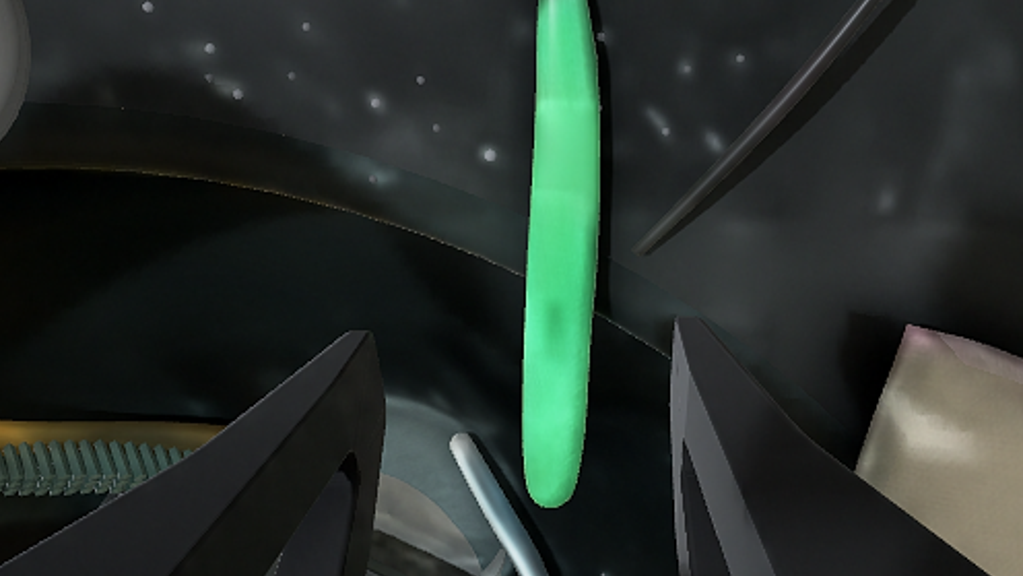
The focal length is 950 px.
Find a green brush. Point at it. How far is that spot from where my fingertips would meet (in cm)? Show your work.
Where the fingertips would meet: pixel (525, 364), depth ≈ 11.7 cm
Green brush: pixel (574, 91), depth ≈ 18.5 cm
Forward = object depth - fingertip depth = 18.5 - 11.7 = 6.8 cm
Right of the fingertips ≈ 0.5 cm
Down from the fingertips ≈ -4.7 cm
Straight-line distance = √(forward² + right² + down²) = √(6.8² + 0.5² + (-4.7)²) = 8.3 cm
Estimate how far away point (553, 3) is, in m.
0.181
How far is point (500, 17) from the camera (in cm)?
18.9
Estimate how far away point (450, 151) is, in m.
0.198
